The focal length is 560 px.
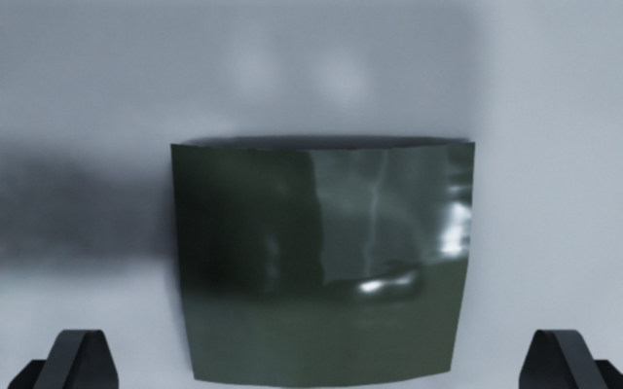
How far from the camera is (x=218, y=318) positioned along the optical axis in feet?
0.466

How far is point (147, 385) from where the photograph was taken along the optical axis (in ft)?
0.526

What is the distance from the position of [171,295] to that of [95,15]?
2.83 inches

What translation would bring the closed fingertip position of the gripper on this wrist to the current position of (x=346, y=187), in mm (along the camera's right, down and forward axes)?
(6, -31, 10)

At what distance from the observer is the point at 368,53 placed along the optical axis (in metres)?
0.125

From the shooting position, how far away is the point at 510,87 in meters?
0.128

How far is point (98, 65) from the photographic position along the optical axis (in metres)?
0.126

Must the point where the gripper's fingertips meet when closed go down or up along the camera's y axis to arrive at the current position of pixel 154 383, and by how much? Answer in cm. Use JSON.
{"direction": "down", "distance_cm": 2.5}

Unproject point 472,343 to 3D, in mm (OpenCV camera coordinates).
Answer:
(45, 41, 155)

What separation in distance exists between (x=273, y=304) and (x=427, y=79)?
6.5 cm

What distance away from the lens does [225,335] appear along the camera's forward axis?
0.475ft

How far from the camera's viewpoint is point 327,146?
0.133 m

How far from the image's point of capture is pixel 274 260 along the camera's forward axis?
0.134m

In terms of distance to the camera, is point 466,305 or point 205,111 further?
point 466,305

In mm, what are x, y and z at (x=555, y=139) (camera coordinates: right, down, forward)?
(58, -13, 133)

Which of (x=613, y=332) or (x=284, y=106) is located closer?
(x=284, y=106)

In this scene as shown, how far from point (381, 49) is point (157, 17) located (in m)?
0.050

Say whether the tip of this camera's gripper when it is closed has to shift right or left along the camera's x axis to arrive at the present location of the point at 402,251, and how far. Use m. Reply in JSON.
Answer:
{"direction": "right", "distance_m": 0.020}

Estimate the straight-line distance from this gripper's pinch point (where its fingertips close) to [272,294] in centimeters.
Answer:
2.1

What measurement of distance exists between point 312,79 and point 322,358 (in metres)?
0.072

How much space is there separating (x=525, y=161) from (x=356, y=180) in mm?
42

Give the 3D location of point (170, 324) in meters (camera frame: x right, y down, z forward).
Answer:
(-0.038, 0.035, 0.152)

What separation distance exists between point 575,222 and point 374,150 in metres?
0.057

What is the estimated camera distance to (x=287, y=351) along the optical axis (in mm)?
145
